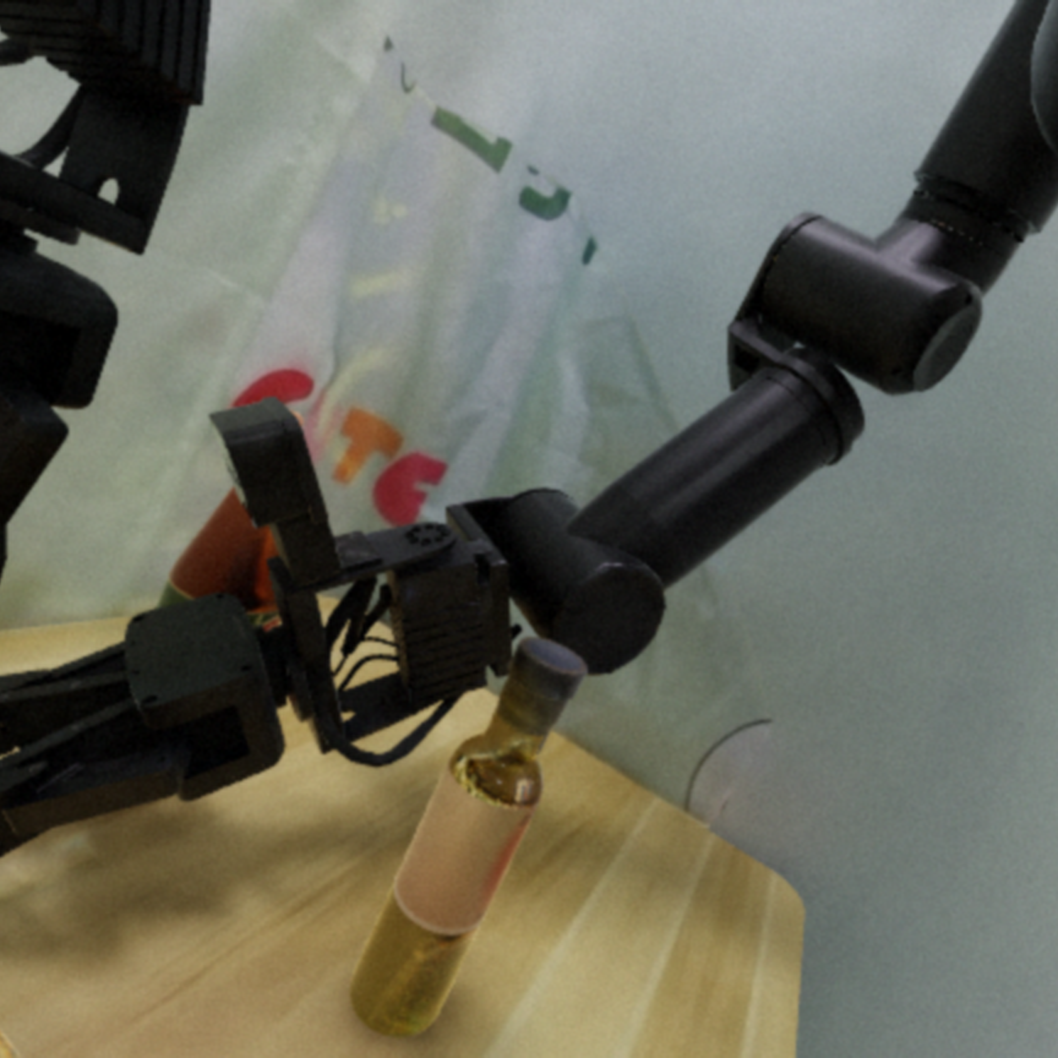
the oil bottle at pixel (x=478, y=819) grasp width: 44 mm
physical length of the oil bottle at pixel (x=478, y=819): 149 mm
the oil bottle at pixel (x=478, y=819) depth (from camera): 274 mm
